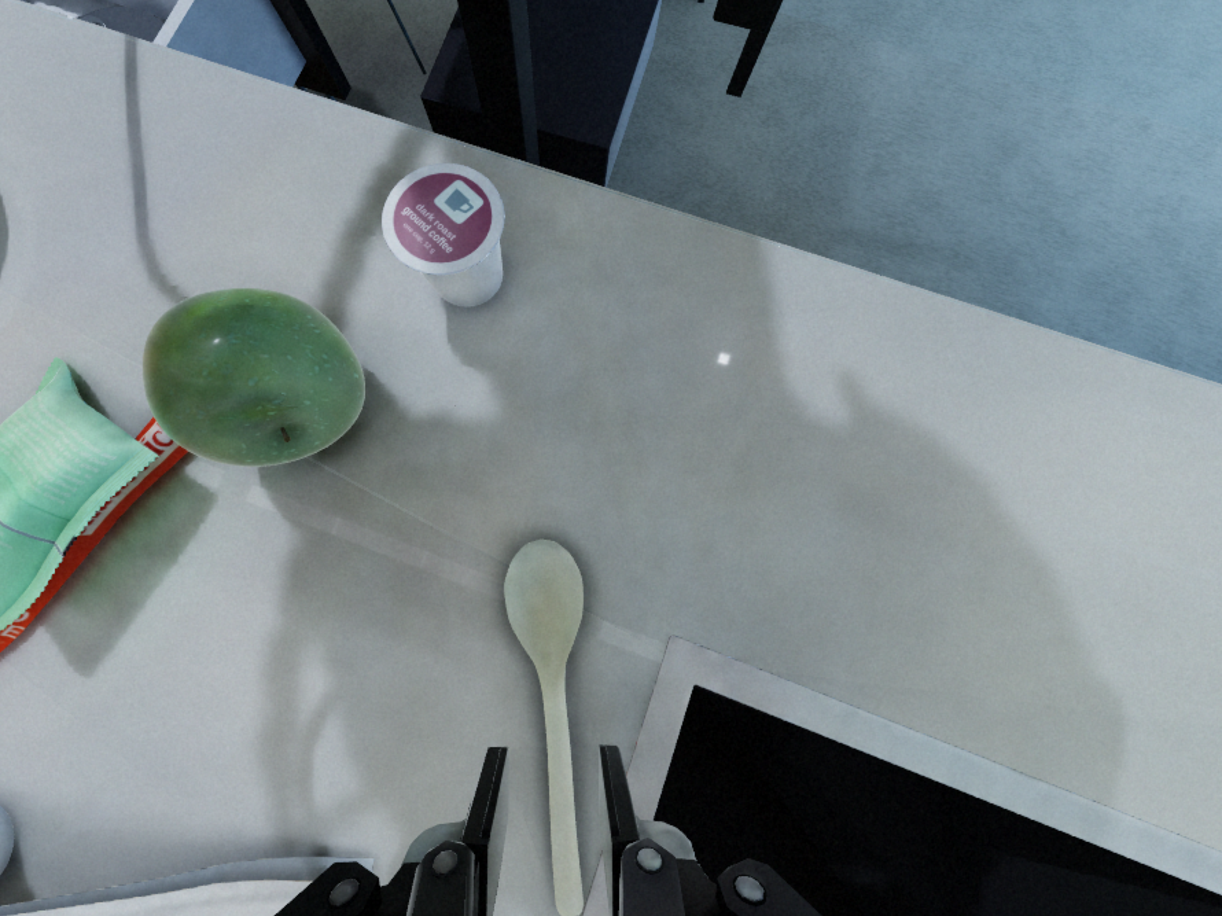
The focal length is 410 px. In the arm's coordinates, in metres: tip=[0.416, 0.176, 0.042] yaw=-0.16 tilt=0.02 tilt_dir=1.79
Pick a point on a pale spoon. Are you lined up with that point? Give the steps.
Pale spoon: at (543, 624)
Where the gripper would land: (556, 710)
Error right in the image: about -0.006 m
Error up in the image: about 0.031 m
Image right, in the arm's axes = (cos(yaw), sin(yaw)) = (cos(-0.16), sin(-0.16)) = (0.987, -0.159)
Image up, in the arm's axes = (-sin(yaw), cos(yaw)) = (0.159, 0.987)
Move = error right * image right + error up * image up = -0.006 * (0.987, -0.159) + 0.031 * (0.159, 0.987) = (-0.001, 0.032) m
Goal = tip + move = (0.416, 0.176) + (-0.001, 0.032) = (0.415, 0.208) m
Length of the move = sqrt((-0.001)^2 + 0.032^2) = 0.032 m
Lined up (within 0.02 m)? 0.032 >= 0.02, so no
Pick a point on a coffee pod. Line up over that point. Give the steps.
Coffee pod: at (468, 214)
Where the gripper would land: (556, 710)
Error right in the image: about -0.035 m
Error up in the image: about 0.201 m
Image right, in the arm's axes = (cos(yaw), sin(yaw)) = (cos(-0.16), sin(-0.16)) = (0.987, -0.159)
Image up, in the arm's axes = (-sin(yaw), cos(yaw)) = (0.159, 0.987)
Move = error right * image right + error up * image up = -0.035 * (0.987, -0.159) + 0.201 * (0.159, 0.987) = (-0.003, 0.204) m
Goal = tip + move = (0.416, 0.176) + (-0.003, 0.204) = (0.413, 0.380) m
Length of the move = sqrt((-0.003)^2 + 0.204^2) = 0.204 m
Lined up before the move (within 0.02 m)? 0.204 >= 0.02, so no
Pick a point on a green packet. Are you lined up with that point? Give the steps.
Green packet: at (74, 451)
Where the gripper would land: (556, 710)
Error right in the image: about -0.195 m
Error up in the image: about 0.105 m
Image right, in the arm's axes = (cos(yaw), sin(yaw)) = (cos(-0.16), sin(-0.16)) = (0.987, -0.159)
Image up, in the arm's axes = (-sin(yaw), cos(yaw)) = (0.159, 0.987)
Move = error right * image right + error up * image up = -0.195 * (0.987, -0.159) + 0.105 * (0.159, 0.987) = (-0.176, 0.135) m
Goal = tip + move = (0.416, 0.176) + (-0.176, 0.135) = (0.240, 0.311) m
Length of the move = sqrt((-0.176)^2 + 0.135^2) = 0.222 m
Lined up (within 0.02 m)? 0.222 >= 0.02, so no
